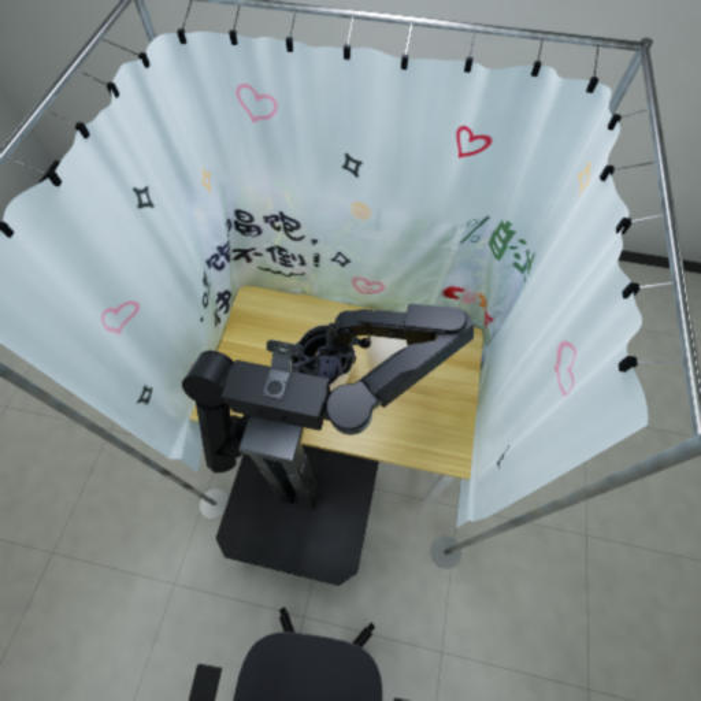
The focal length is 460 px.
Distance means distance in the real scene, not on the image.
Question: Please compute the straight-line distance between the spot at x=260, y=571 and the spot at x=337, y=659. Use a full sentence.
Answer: The direct distance between the spot at x=260, y=571 and the spot at x=337, y=659 works out to 2.2 feet.

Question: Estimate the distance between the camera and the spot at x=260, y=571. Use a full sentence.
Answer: Seen from the camera, the spot at x=260, y=571 lies at a depth of 6.9 feet.

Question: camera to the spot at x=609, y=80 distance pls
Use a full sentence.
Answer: From the lens, the spot at x=609, y=80 is about 6.6 feet away.

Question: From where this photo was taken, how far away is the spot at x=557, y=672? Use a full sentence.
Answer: The z-distance from the camera to the spot at x=557, y=672 is 6.3 feet.

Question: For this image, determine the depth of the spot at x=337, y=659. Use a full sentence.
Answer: The distance from the camera to the spot at x=337, y=659 is 5.1 feet.

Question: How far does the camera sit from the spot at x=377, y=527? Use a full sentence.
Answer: The estimated depth of the spot at x=377, y=527 from the camera is 7.2 feet.

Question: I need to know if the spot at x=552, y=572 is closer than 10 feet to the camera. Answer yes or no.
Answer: Yes

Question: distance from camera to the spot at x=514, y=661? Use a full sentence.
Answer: The spot at x=514, y=661 sits 6.4 feet from the camera.

